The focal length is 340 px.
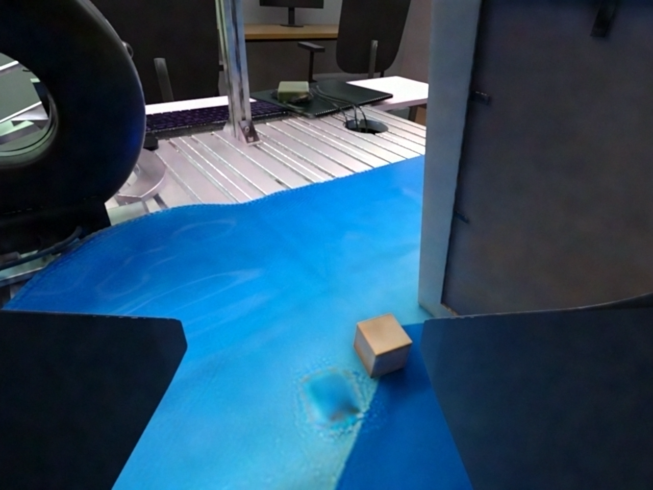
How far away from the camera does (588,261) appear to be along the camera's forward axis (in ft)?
0.501

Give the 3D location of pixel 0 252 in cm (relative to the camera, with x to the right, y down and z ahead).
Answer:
(-30.5, 0.7, 31.4)

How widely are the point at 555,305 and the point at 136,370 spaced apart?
0.198 meters

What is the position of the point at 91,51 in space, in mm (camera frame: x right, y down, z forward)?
(-198, -163, 282)

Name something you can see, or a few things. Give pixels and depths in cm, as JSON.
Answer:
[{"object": "olive-green block", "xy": [290, 92], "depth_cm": 79.2}, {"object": "small wooden cube", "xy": [393, 347], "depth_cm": 23.2}]

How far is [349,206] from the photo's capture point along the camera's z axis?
0.448 metres

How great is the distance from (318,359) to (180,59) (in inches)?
52.91

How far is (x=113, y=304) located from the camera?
28.7cm

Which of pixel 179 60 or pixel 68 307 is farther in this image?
pixel 179 60

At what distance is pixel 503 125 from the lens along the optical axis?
0.498 ft

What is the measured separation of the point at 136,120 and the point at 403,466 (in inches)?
14.54

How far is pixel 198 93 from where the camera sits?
4.394 ft

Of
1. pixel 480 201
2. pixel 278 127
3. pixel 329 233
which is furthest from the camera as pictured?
pixel 278 127

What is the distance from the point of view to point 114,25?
3.459 ft

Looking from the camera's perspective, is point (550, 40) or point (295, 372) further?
point (295, 372)

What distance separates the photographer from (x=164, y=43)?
3.818 ft

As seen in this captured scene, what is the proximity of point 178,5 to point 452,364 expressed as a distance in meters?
1.430

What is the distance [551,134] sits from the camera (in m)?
0.137
